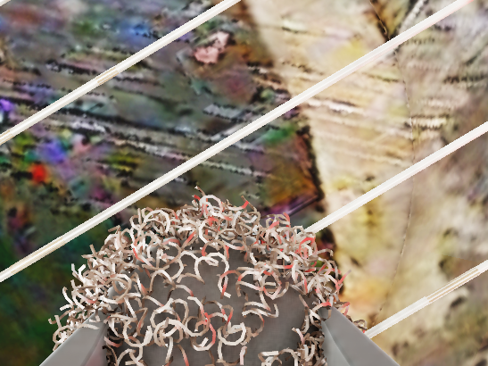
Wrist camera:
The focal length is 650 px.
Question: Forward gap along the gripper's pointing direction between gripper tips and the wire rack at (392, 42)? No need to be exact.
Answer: 0.04 meters

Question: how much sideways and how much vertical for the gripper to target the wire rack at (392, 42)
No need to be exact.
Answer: right 0.04 meters / up 0.04 meters

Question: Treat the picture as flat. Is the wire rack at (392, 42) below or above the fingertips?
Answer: above

